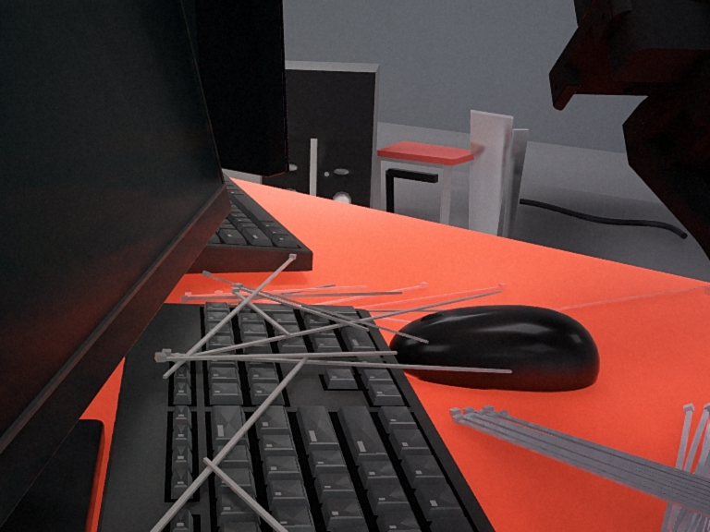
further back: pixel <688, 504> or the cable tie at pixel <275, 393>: The cable tie at pixel <275, 393>.
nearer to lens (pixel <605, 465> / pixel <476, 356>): Pixel <605, 465>.
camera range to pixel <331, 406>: 41.7 centimeters.
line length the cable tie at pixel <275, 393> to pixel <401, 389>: 7.0 centimeters.
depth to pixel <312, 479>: 35.1 centimeters.
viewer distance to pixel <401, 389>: 44.5 centimeters.
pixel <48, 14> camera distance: 30.7 centimeters.
